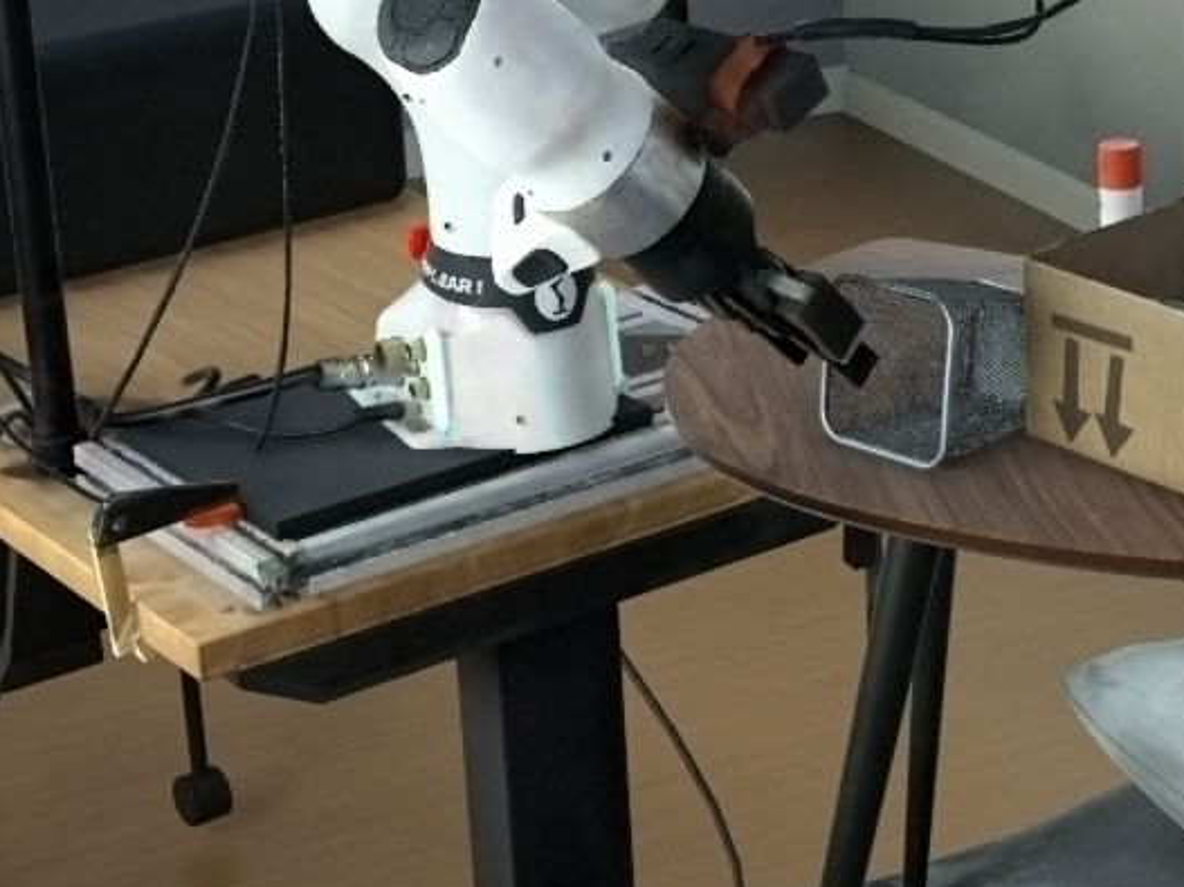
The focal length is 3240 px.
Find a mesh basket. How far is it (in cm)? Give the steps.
Location: (1005, 346)
Endpoints: (919, 469), (931, 278)
Size in the image = √((931 − 919)² + (469 − 278)²) = 191 px
Actual size ≈ 11.3 cm
Distance = focal length × actual size / size in the image = 3240 × 11.3 / 191 = 191.7 cm
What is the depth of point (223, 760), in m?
3.598
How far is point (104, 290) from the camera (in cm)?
276.4
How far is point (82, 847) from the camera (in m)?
3.413
